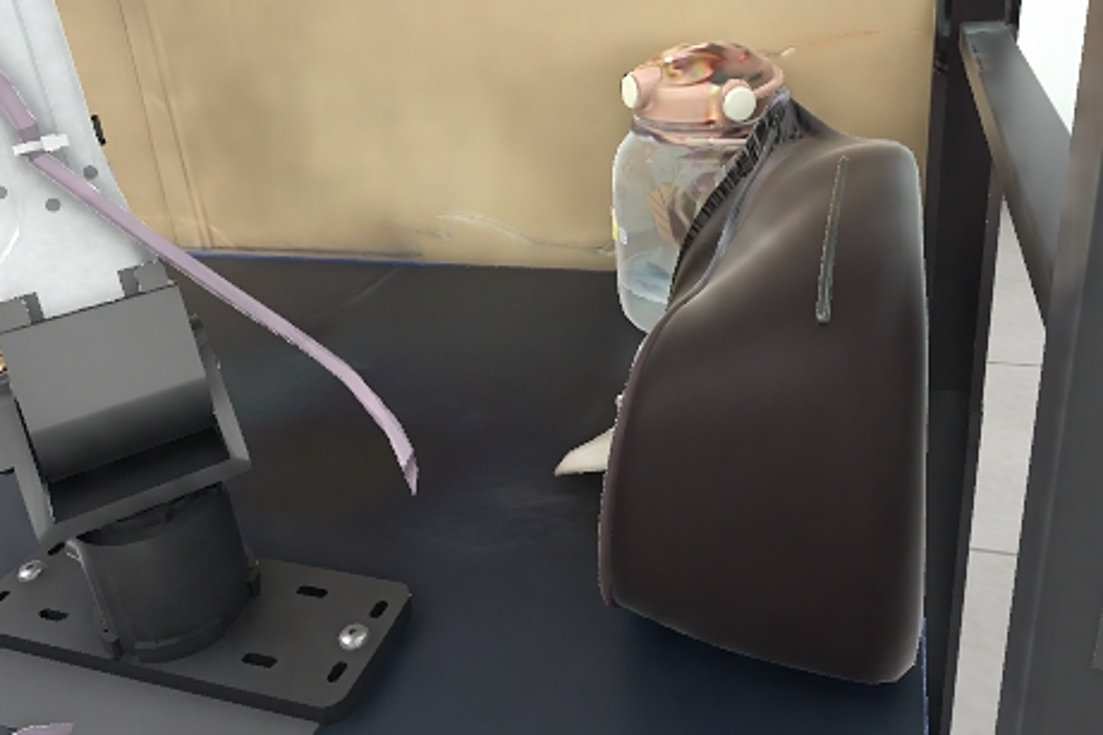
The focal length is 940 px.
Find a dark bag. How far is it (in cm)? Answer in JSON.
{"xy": [764, 460], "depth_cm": 30.3}
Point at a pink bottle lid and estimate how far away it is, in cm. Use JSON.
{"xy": [687, 99], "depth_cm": 55.0}
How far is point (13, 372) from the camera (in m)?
0.35
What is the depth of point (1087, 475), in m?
0.15
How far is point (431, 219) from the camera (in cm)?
78.0
